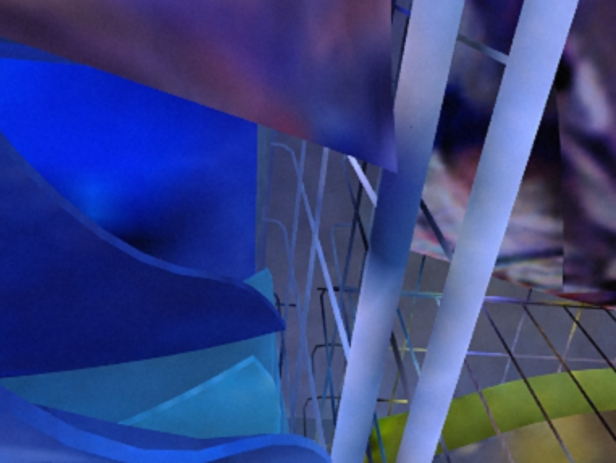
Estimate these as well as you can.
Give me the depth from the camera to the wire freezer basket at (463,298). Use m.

It's roughly 0.078 meters from the lens.

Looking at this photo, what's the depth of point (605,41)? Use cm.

It's roughly 16.7 centimeters from the lens.

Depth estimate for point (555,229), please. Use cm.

Looks like 21.1 centimeters.

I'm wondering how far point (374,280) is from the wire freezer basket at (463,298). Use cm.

It comes to 1.2 centimeters.

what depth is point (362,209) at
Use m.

Close to 0.369 meters.

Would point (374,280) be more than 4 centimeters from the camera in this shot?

yes

